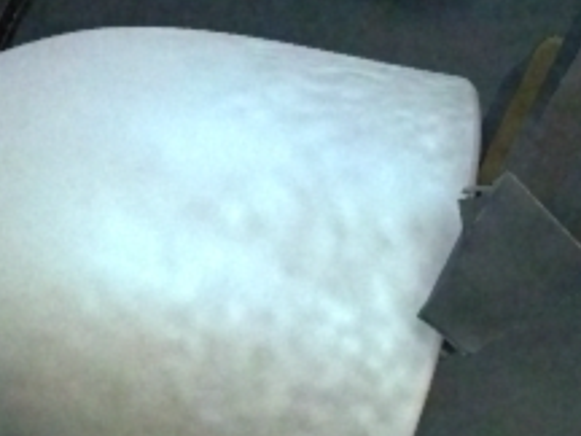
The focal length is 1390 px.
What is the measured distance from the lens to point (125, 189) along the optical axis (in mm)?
277

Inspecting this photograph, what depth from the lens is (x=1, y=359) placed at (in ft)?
0.93

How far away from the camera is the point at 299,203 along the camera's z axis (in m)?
0.28

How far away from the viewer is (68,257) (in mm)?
276

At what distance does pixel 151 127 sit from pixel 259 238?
3.2cm

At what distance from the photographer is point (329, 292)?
0.27 meters

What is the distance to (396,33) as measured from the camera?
62.7 centimetres

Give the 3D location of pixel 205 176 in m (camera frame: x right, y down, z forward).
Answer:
(-0.017, -0.008, 0.278)

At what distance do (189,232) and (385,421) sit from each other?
53 mm

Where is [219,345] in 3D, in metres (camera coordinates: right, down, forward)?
(-0.014, 0.025, 0.274)

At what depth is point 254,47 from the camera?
310mm

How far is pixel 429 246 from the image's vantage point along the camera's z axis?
278 millimetres

